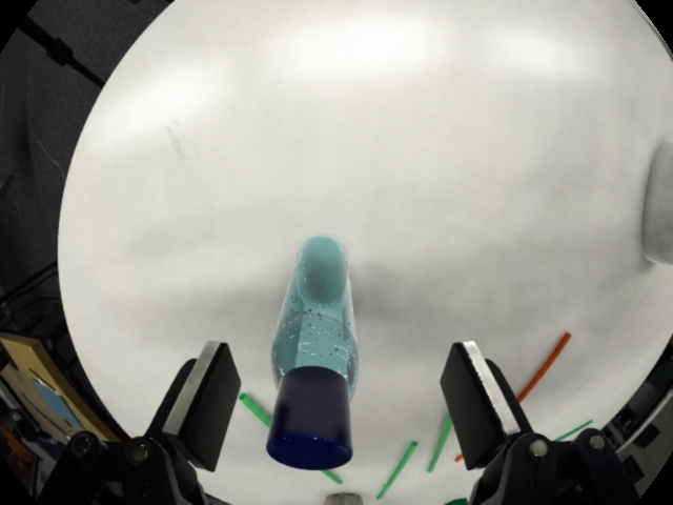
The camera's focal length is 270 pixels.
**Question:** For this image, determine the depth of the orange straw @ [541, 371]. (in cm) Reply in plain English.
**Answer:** From where the picture was taken, the orange straw @ [541, 371] is about 21.0 cm away.

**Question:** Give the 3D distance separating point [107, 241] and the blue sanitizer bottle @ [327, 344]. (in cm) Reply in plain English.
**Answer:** Measured point to point, point [107, 241] and the blue sanitizer bottle @ [327, 344] are 19.2 cm apart.

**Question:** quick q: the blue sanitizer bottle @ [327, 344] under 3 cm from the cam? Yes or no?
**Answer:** No.

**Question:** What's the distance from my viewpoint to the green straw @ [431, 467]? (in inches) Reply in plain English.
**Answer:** From the lens, the green straw @ [431, 467] is about 11.1 in away.

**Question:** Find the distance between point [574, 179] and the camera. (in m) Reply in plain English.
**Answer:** The depth of point [574, 179] is 0.139 m.

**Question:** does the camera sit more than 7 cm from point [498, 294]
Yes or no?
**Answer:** Yes.

